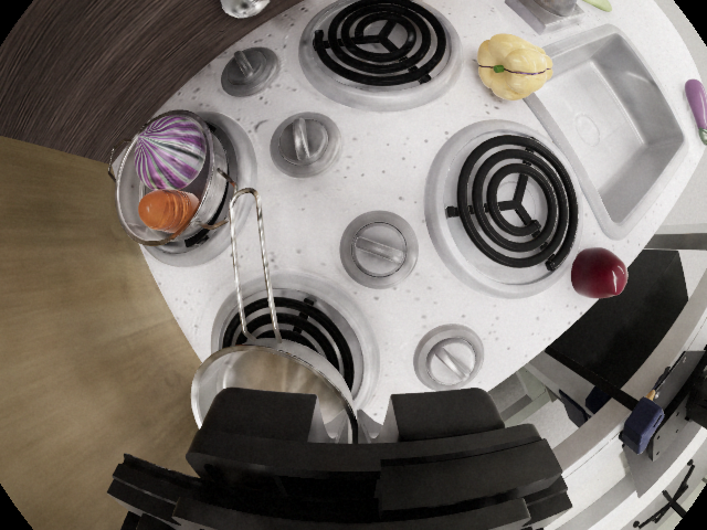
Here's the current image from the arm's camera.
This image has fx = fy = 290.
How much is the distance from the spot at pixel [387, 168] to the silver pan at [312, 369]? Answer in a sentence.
Measured in 3D, the distance from the spot at pixel [387, 168] to the silver pan at [312, 369] is 14 centimetres.
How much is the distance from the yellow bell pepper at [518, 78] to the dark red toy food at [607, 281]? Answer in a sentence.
Measured in 3D, the distance from the yellow bell pepper at [518, 78] to the dark red toy food at [607, 281] is 15 centimetres.
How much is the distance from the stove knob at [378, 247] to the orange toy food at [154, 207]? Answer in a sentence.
Measured in 3D, the distance from the stove knob at [378, 247] to the orange toy food at [154, 207] is 13 centimetres.
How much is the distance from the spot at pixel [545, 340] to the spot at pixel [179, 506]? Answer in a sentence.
Measured in 3D, the distance from the spot at pixel [545, 340] to the spot at pixel [179, 506] is 24 centimetres.
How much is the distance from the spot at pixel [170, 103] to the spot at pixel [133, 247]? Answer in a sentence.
Measured in 3D, the distance from the spot at pixel [170, 103] to the spot at pixel [133, 247] is 14 centimetres.
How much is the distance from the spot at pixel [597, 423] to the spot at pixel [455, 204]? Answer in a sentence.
Measured in 3D, the distance from the spot at pixel [597, 423] to the spot at pixel [455, 204] is 30 centimetres.
